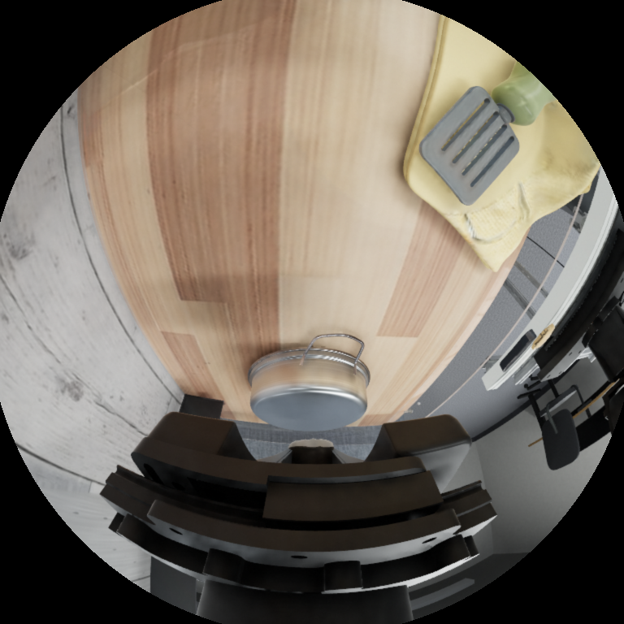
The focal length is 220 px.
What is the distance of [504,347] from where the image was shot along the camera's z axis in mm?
1147

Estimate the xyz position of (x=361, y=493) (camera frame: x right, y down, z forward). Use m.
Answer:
(0.008, 0.030, 0.027)

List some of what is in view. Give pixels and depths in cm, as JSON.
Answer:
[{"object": "silver metal pot", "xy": [335, 387], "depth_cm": 12.8}]

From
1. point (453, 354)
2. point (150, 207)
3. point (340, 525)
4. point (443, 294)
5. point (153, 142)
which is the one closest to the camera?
point (340, 525)

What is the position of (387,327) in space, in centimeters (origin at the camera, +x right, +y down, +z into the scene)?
(4.6, 0.9, 13.0)

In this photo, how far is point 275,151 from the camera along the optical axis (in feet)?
0.223

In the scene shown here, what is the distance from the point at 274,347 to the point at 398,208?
0.109m

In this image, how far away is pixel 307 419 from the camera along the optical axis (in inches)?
6.20

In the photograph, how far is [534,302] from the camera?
87.1 centimetres

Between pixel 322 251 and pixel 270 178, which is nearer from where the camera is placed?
pixel 270 178

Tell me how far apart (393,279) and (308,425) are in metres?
0.133

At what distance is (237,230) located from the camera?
90mm

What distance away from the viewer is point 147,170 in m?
0.066

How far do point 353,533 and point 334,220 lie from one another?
0.317 feet

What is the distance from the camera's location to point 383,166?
7.1 centimetres

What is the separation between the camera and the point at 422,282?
108 mm

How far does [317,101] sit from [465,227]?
0.079 metres

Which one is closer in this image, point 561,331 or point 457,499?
point 457,499
